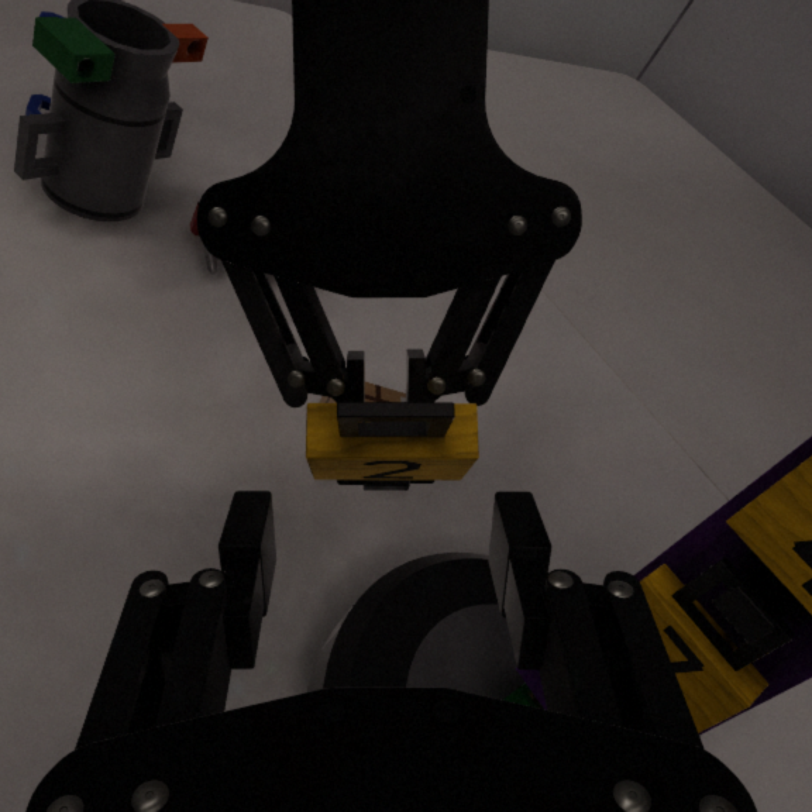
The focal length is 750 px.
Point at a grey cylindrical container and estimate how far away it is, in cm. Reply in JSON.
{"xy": [120, 136], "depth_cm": 38.1}
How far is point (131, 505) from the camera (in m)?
0.309
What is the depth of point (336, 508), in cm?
35.2
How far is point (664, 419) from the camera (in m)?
0.525
